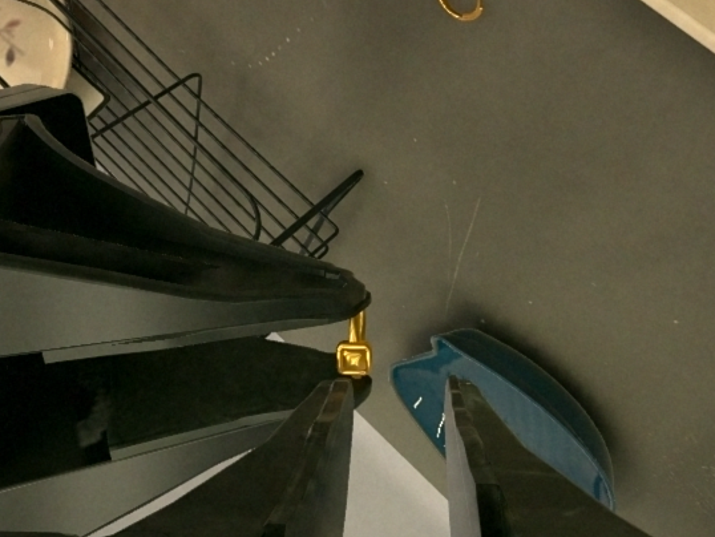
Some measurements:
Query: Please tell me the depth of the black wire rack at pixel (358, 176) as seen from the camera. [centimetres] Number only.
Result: 39.1
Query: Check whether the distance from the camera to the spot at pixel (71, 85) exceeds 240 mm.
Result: yes
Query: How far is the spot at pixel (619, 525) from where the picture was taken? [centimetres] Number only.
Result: 7.6
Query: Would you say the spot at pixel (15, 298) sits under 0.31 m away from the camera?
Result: yes
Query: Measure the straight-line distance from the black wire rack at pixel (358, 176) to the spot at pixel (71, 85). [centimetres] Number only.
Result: 25.2
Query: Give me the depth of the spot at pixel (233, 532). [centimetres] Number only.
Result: 7.4
